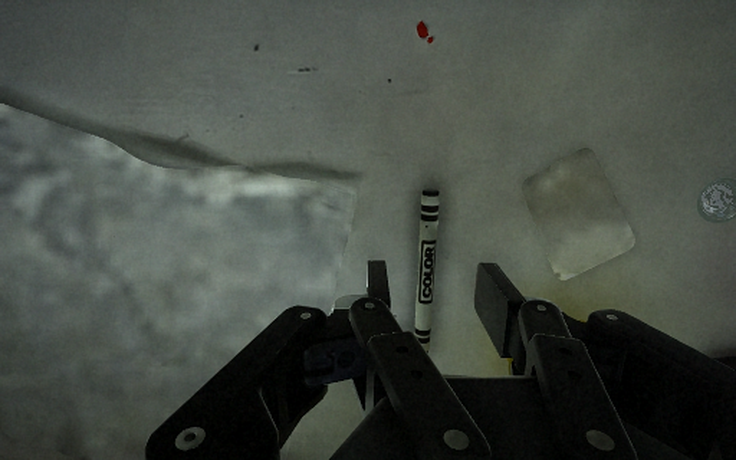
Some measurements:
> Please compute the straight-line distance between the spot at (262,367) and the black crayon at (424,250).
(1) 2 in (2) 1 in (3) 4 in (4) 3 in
3
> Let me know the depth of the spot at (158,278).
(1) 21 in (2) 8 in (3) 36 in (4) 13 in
2
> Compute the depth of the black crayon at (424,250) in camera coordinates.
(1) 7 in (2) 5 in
1
